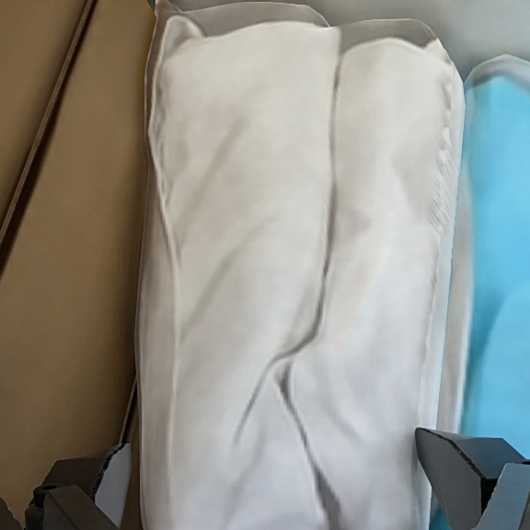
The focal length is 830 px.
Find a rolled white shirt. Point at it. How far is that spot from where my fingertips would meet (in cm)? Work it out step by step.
Where the fingertips would meet: pixel (271, 442), depth ≈ 22.9 cm
Rolled white shirt: pixel (257, 217), depth ≈ 26.2 cm
Ahead = object depth − fingertip depth = 26.2 − 22.9 = 3.3 cm
Right of the fingertips ≈ -0.3 cm
Down from the fingertips ≈ -6.4 cm
Straight-line distance = √(ahead² + right² + down²) = √(3.3² + (-0.3)² + (-6.4)²) = 7.2 cm
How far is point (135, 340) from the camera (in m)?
0.261
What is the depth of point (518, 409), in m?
0.244
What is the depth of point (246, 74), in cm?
28.1
